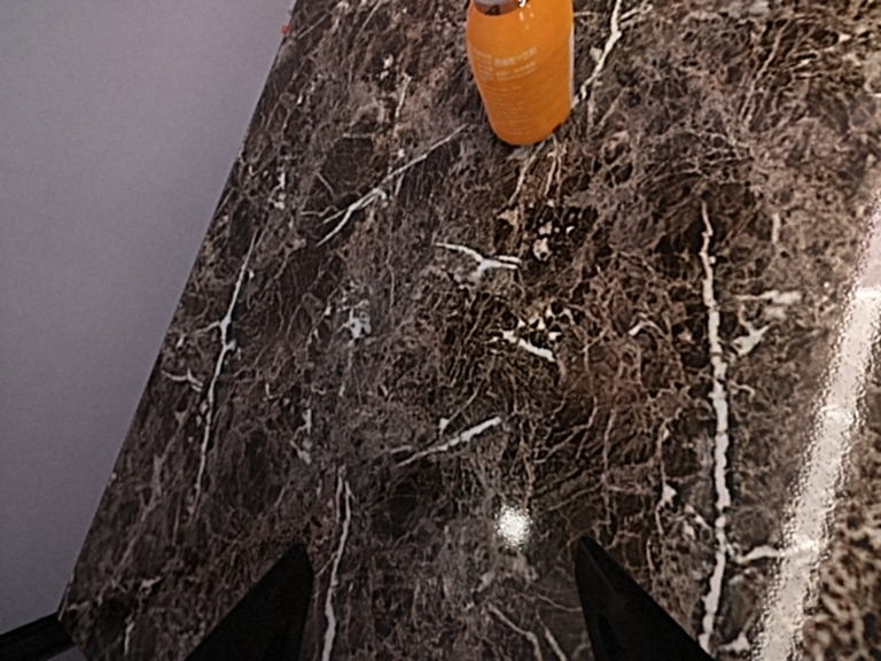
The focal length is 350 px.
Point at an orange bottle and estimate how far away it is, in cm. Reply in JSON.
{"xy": [527, 63], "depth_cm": 19.9}
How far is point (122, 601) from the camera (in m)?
0.34
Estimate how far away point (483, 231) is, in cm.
26.7
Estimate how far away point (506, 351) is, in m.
0.24
